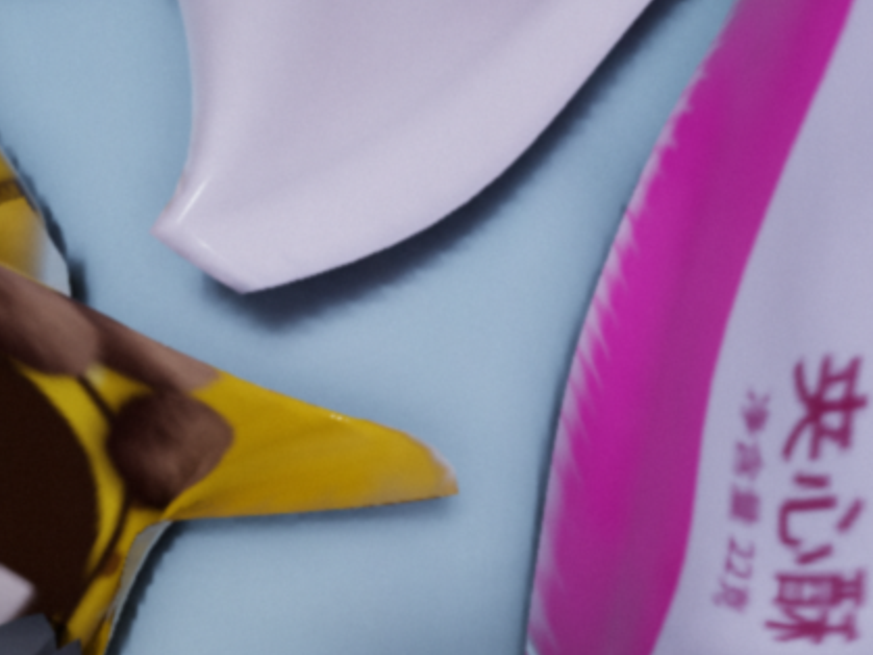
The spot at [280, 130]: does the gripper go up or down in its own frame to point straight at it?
Up.

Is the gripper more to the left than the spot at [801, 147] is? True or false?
True.

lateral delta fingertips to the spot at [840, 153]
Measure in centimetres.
4.4 cm to the right.

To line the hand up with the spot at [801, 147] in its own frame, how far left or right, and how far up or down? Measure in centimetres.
4.2 cm to the right, 5.4 cm up.

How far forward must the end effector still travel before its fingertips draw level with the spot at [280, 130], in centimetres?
Around 1.5 cm.

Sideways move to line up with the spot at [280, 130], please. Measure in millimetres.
10 mm to the left.

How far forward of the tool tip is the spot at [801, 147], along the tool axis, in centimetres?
Around 1.0 cm.

